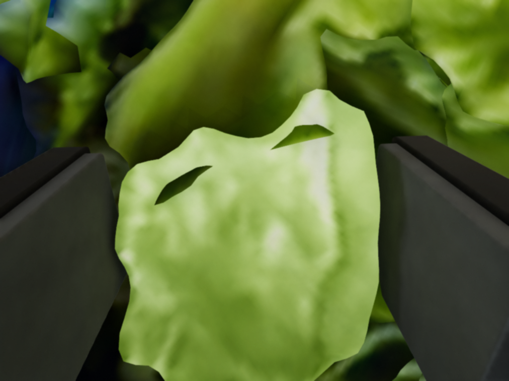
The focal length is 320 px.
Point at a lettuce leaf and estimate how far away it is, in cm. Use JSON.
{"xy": [306, 241], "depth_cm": 5.9}
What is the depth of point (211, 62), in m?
0.07
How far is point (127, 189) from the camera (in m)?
0.06
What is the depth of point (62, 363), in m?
0.04
